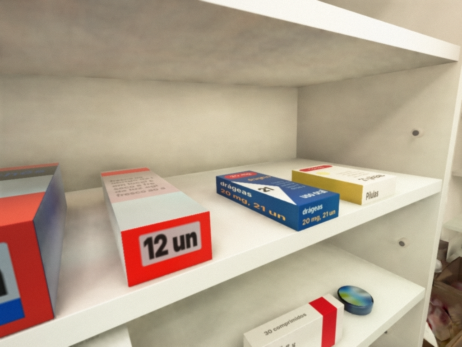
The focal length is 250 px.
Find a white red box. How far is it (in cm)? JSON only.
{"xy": [149, 236], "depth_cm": 12.0}
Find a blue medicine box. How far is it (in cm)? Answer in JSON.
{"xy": [275, 196], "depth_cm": 18.7}
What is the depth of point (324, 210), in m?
0.18
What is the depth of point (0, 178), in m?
0.17
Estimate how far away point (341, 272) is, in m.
0.36
